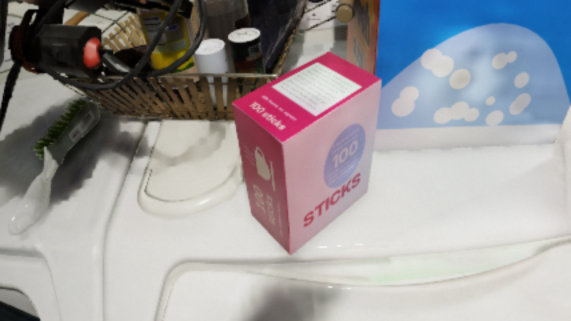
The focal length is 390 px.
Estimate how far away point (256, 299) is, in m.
0.368
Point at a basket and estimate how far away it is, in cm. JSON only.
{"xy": [176, 99], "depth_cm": 48.0}
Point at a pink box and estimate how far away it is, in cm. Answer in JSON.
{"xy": [284, 136], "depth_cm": 27.2}
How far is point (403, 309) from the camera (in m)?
0.351
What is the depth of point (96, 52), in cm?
27.5
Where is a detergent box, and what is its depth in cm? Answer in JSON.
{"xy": [492, 55], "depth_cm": 35.8}
